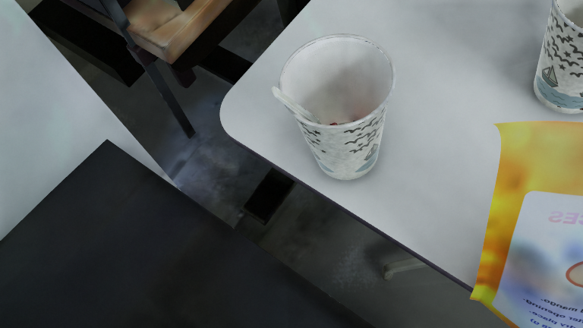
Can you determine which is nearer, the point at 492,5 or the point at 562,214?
the point at 562,214

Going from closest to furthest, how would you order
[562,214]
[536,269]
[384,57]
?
[562,214] → [536,269] → [384,57]

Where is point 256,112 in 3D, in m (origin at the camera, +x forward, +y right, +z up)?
(0.507, -0.036, 0.054)

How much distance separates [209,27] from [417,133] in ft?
1.167

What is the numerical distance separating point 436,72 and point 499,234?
0.246 m

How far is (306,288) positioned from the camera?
67.3 cm

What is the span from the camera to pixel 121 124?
34.17 inches

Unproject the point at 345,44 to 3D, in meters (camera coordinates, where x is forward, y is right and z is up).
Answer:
(0.392, 0.043, 0.097)

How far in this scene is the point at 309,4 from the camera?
0.566m

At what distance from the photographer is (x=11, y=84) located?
669 mm

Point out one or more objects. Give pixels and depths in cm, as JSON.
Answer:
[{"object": "paper cup", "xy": [334, 72], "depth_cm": 42.0}]

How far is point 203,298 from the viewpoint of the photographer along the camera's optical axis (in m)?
0.685

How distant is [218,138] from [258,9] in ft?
1.663

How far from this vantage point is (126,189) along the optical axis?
2.617 ft

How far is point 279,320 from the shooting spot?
0.655 metres

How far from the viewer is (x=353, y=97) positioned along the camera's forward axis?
444 millimetres

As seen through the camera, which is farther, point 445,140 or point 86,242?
point 86,242

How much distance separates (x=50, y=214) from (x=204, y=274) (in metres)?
0.294
